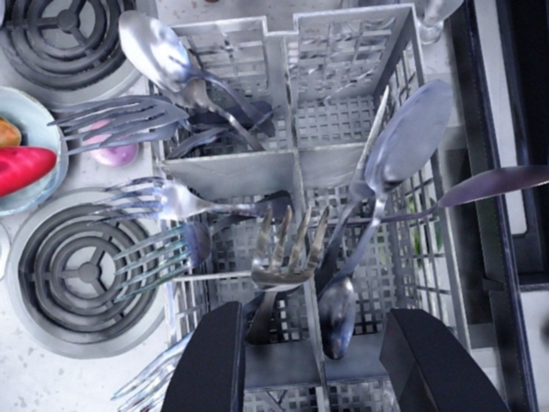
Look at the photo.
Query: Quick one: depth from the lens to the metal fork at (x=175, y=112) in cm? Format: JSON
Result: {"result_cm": 21.1}
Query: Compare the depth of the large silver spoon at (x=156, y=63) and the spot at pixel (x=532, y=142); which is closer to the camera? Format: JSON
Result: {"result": "large silver spoon at (x=156, y=63)"}
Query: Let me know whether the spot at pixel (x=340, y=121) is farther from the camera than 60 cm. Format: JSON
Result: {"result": false}
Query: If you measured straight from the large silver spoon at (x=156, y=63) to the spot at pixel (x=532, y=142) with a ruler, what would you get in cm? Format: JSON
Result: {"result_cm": 27.6}
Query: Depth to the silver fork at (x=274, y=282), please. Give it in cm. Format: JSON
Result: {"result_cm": 22.5}
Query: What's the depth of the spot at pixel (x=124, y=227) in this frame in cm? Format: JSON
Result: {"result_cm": 33.7}
